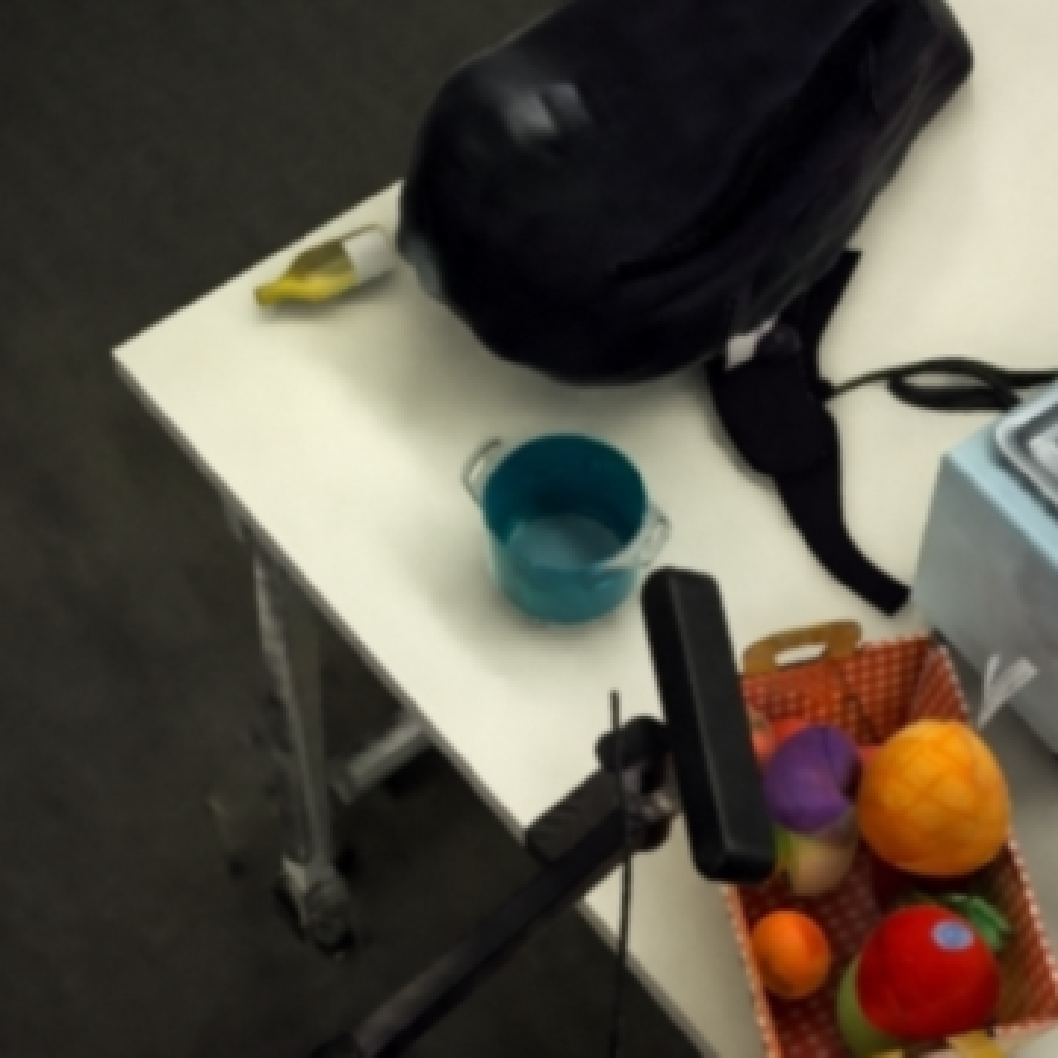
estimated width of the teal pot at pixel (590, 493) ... 0.12 m.
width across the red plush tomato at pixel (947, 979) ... 0.08 m.
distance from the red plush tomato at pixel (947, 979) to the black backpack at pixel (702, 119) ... 0.64 m.
